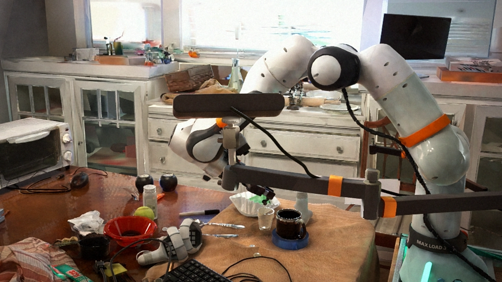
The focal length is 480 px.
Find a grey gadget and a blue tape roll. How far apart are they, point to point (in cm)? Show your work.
Grey gadget: pixel (180, 248), depth ≈ 124.7 cm
Blue tape roll: pixel (284, 242), depth ≈ 136.0 cm
Gap across the image ≈ 27.8 cm
Depth gap = 136.0 - 124.7 = 11.3 cm
Distance = √(gap across the image² + depth gap²) = √(27.8² + 11.3²) = 30.0 cm
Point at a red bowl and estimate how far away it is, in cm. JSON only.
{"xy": [140, 225], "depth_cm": 144.9}
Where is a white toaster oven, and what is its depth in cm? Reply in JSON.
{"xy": [23, 155], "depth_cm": 179.9}
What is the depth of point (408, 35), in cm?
260.9
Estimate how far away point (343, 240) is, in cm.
142.0
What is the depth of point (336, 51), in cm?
107.6
